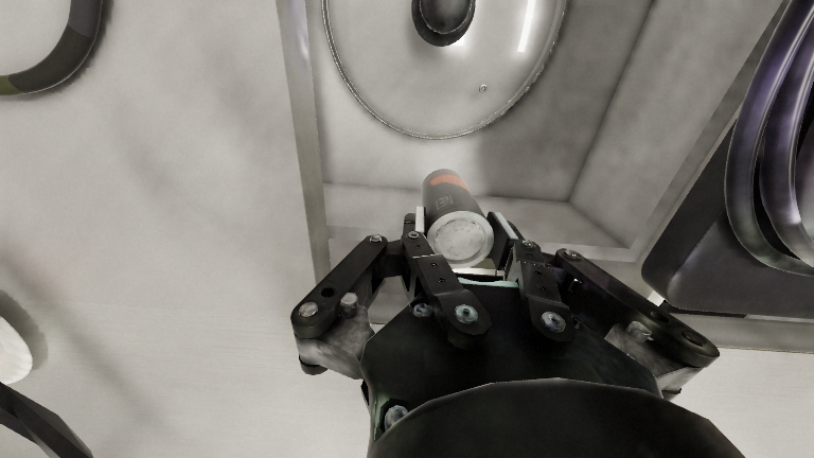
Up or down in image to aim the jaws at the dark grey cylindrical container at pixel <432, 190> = up
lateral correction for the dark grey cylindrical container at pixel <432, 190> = left
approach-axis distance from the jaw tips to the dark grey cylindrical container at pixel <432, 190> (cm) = 2.3
